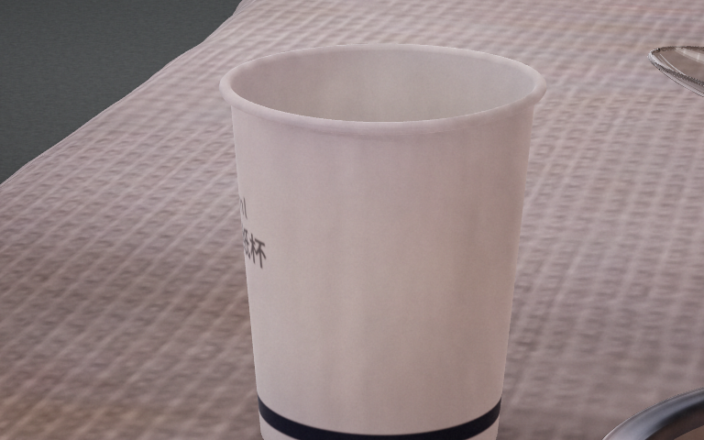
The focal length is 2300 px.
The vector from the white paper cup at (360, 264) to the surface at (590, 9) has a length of five hundred twenty-three millimetres.
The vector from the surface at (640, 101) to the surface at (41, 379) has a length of three hundred thirty-nine millimetres.
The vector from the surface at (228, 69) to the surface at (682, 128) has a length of one hundred eighty-five millimetres.
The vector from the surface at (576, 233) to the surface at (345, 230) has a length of two hundred eleven millimetres.
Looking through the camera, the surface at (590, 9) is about one thousand five millimetres away.
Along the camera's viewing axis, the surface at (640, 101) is eight hundred fifty-one millimetres out.
